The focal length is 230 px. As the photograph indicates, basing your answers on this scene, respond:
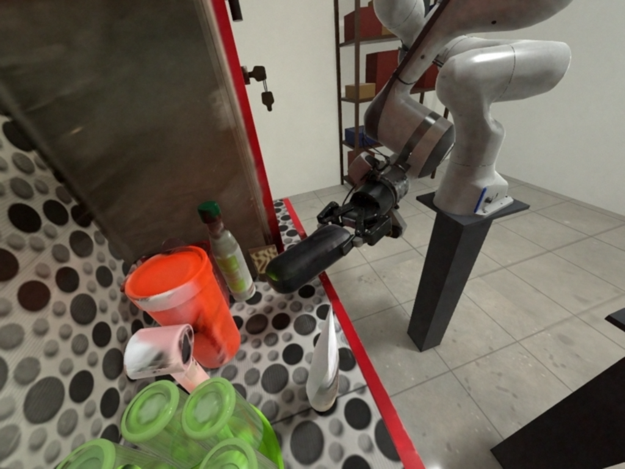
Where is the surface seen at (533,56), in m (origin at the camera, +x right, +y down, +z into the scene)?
(0.451, -0.363, 0.462)

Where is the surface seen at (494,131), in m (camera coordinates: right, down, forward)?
(0.434, -0.246, 0.541)

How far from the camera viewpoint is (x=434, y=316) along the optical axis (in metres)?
0.975

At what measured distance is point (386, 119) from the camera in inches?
16.99

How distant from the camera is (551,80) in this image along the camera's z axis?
48.1 cm

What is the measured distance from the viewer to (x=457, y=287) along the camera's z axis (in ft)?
2.931

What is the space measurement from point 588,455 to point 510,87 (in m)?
0.866

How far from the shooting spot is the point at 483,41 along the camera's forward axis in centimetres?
56.0

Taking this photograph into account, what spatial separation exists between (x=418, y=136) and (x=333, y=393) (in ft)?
1.418

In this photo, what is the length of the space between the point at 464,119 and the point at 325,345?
2.025 feet

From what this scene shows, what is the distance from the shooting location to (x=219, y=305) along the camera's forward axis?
34.0 cm

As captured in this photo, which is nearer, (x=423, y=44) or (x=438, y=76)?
(x=423, y=44)

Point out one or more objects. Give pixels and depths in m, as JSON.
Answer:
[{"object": "tall red cabinet door", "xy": [265, 99], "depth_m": 0.392}, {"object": "pink hand fan", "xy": [165, 355], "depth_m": 0.252}, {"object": "orange tumbler", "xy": [182, 272], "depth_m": 0.302}, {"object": "glass bottle", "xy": [220, 240], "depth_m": 0.407}, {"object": "grey tapered wedge", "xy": [325, 375], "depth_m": 0.220}, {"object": "black case", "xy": [301, 265], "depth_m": 0.346}]

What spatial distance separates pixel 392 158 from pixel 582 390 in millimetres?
672

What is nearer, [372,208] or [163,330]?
[163,330]

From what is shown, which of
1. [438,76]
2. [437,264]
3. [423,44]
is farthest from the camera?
[437,264]

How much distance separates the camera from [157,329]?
270 mm

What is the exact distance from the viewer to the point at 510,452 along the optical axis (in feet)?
2.476
